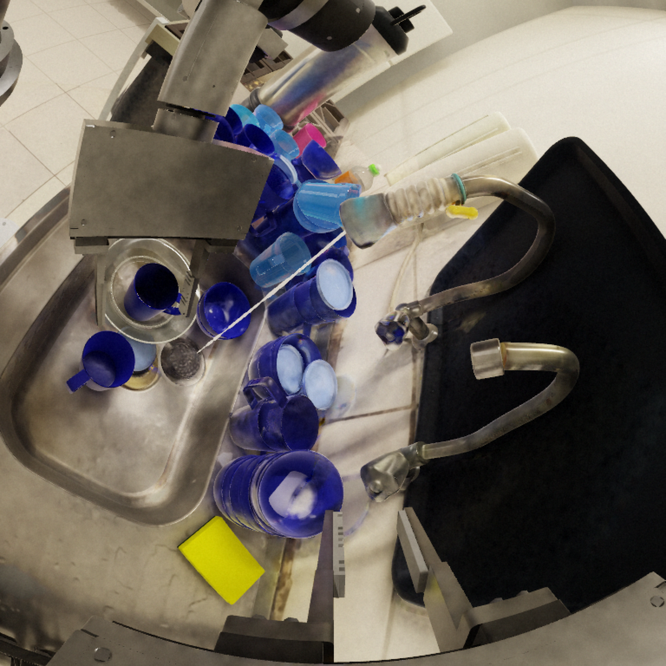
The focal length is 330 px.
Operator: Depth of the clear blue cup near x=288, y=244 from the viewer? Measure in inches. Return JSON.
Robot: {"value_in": 23.7}
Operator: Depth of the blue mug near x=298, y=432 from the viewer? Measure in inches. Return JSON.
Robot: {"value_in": 18.4}
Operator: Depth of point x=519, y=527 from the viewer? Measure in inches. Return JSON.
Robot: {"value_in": 8.1}
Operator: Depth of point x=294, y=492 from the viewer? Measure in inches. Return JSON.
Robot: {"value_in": 15.3}
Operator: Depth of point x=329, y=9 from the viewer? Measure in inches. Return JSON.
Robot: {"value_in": 6.0}
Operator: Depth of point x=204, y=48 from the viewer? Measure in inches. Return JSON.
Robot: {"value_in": 5.5}
